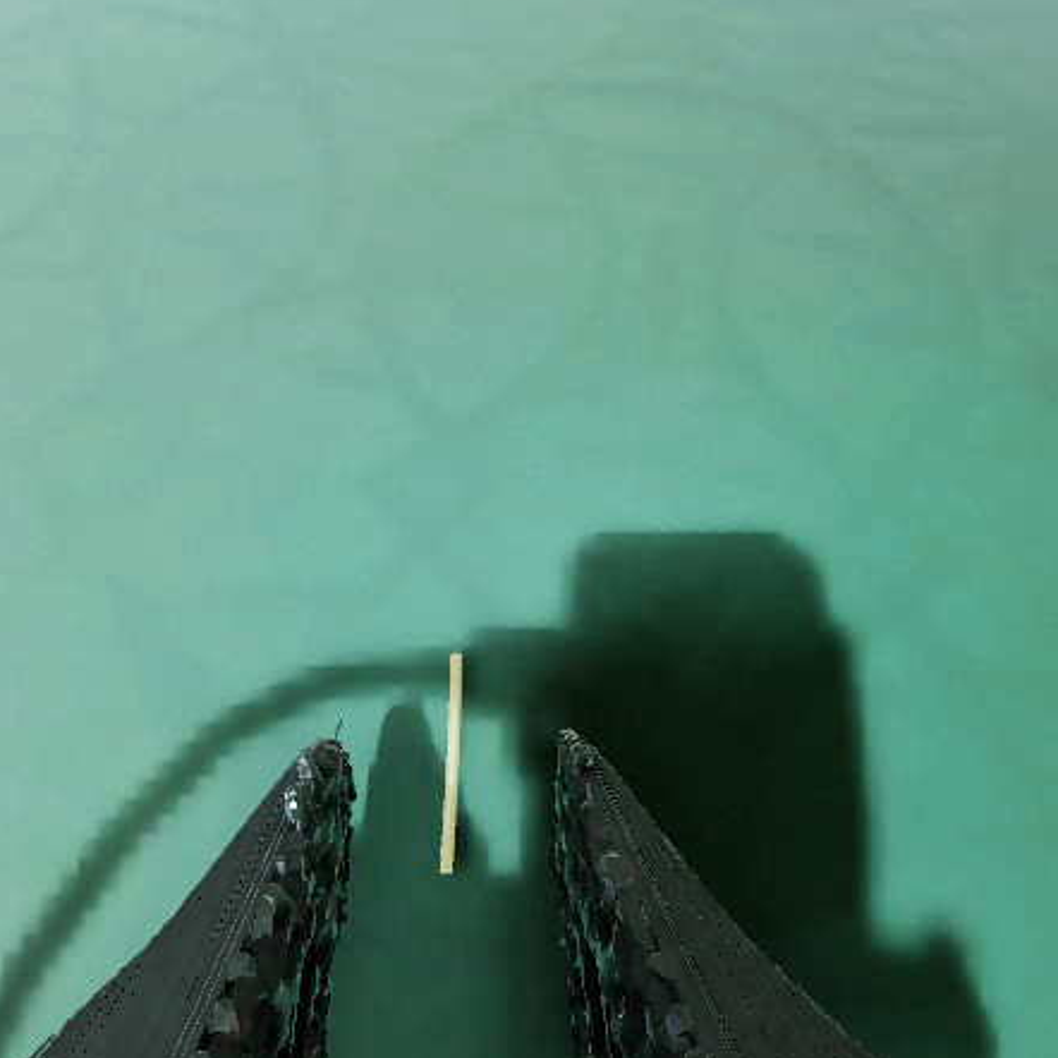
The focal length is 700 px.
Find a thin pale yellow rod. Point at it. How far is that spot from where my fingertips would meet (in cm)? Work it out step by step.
Where the fingertips would meet: pixel (449, 773), depth ~ 9.1 cm
Thin pale yellow rod: pixel (458, 661), depth ~ 11.9 cm
Forward = object depth - fingertip depth = 11.9 - 9.1 = 2.8 cm
Right of the fingertips ~ 0.1 cm
Down from the fingertips ~ -0.9 cm
Distance = sqrt(forward**2 + right**2 + down**2) = sqrt(2.8**2 + 0.1**2 + (-0.9)**2) = 2.9 cm
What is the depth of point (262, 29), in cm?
18.5
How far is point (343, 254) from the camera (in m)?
0.156
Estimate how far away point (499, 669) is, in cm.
12.1
